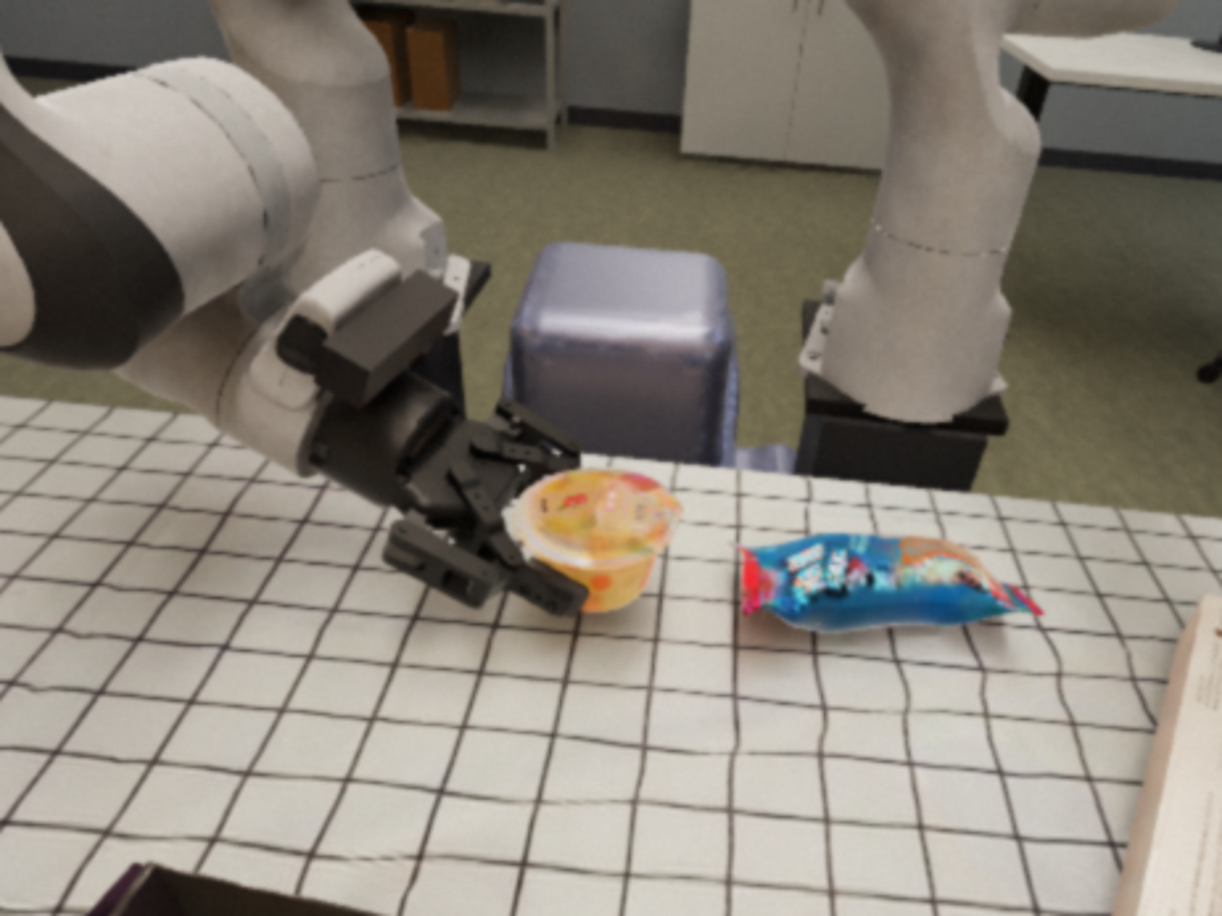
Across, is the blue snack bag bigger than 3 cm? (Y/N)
Y
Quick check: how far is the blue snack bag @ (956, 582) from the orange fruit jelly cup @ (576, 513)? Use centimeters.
In the real scene, the blue snack bag @ (956, 582) and the orange fruit jelly cup @ (576, 513) are separated by 23 cm, point to point.
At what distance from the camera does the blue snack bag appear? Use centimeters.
Seen from the camera, the blue snack bag lies at a depth of 50 cm.
